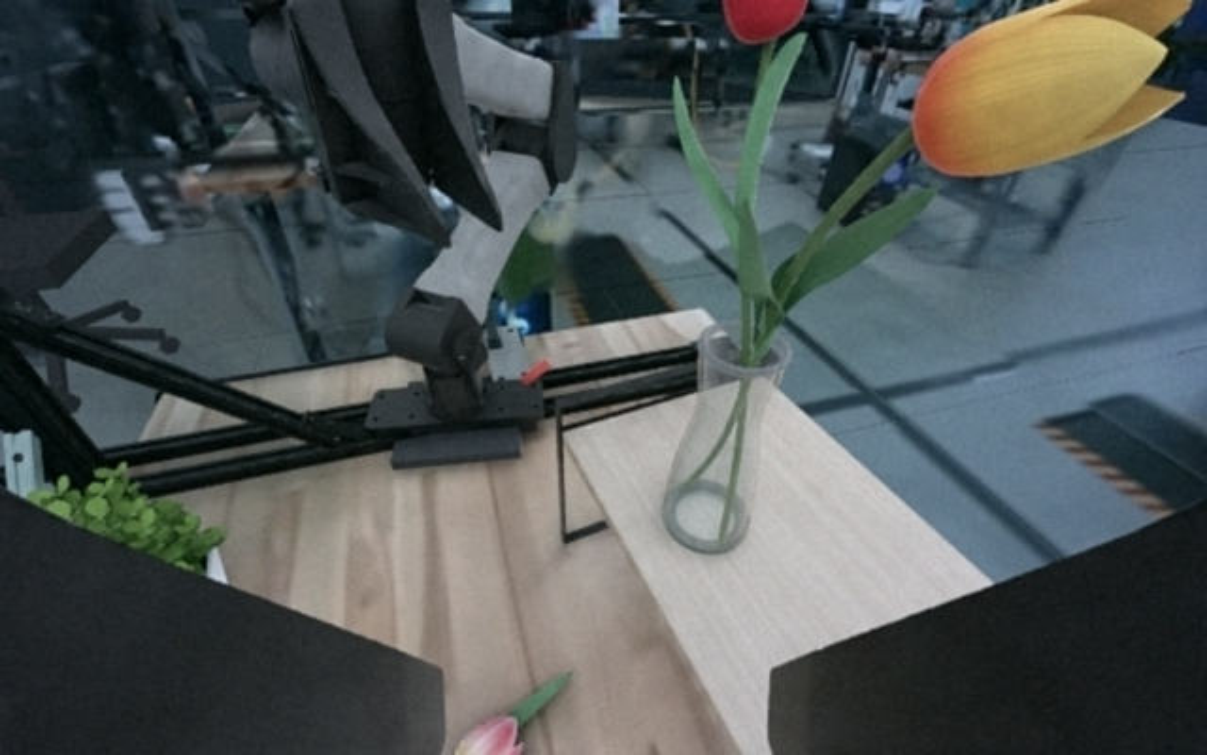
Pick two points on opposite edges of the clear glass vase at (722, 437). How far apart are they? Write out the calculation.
Real span ~ 4.2 cm
Opposite edges: (686, 429), (760, 447)
Apparent span = sqrt((760 - 686)**2 + (447 - 429)**2) = 76 px
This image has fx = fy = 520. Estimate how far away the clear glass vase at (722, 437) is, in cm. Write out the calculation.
Distance from the camera = focal length * real span / apparent span = 520 * 4.2 / 76 = 28.7 cm
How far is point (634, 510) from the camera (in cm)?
36.0
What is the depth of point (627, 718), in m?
0.392
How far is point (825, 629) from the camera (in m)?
0.298
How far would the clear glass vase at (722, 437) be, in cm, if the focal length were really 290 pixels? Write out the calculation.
Distance from the camera = focal length * real span / apparent span = 290 * 4.2 / 76 = 16.0 cm
